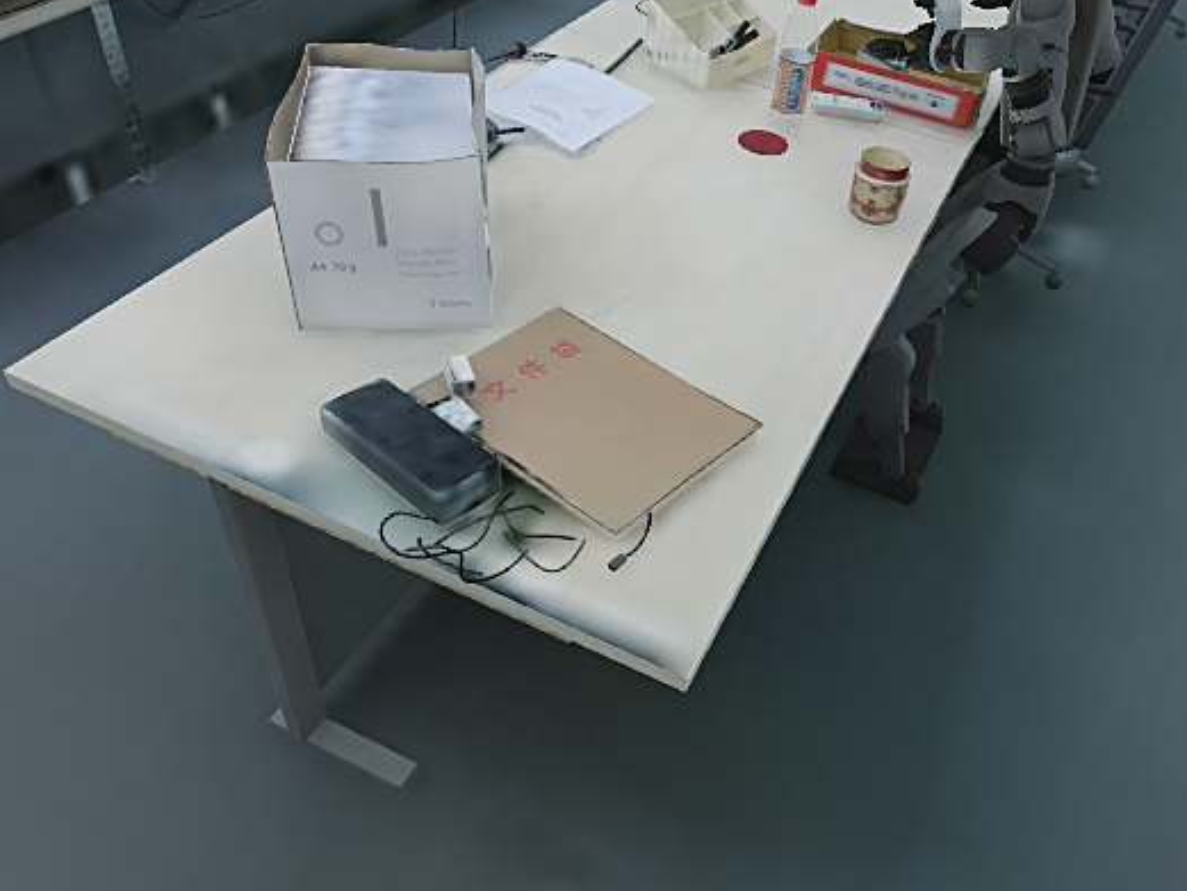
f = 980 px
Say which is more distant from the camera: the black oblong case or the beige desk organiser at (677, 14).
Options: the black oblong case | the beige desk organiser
the beige desk organiser
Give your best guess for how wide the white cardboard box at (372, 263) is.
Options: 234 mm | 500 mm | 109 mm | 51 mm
234 mm
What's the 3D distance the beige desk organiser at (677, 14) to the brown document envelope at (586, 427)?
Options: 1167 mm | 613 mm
1167 mm
